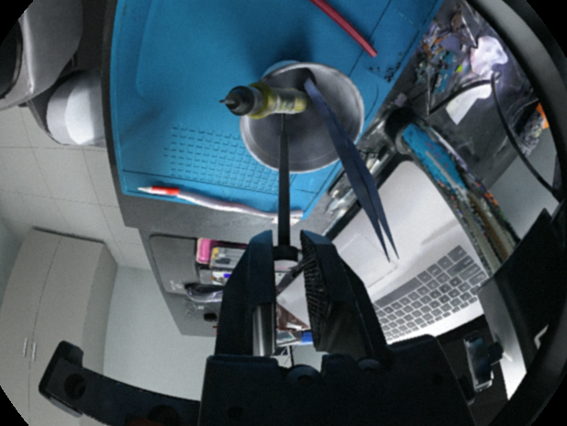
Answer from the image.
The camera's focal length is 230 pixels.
Query: For the toothbrush at (167, 189) and the upright pole at (489, 233), whose distance to the camera is larger?
[A] the upright pole
[B] the toothbrush
Result: [B]
Query: For the yellow black screwdriver at (239, 99) and the tweezers at (361, 179), whose distance to the camera is larger?
[A] the yellow black screwdriver
[B] the tweezers
Result: [B]
Query: For the surface at (491, 234) and the crumpled white wipe at (479, 58), whose distance to the camera is larger?
[A] the crumpled white wipe at (479, 58)
[B] the surface at (491, 234)
Result: [A]
Query: For the surface at (196, 159) and the surface at (386, 245), whose distance to the camera is larger?
[A] the surface at (386, 245)
[B] the surface at (196, 159)
Result: [A]
